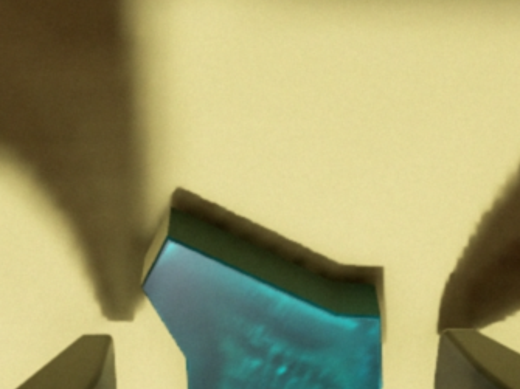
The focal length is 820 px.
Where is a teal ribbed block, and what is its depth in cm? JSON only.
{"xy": [233, 321], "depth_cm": 10.8}
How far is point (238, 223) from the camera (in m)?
0.106
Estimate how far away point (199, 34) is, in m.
0.091
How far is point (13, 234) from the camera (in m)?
0.109
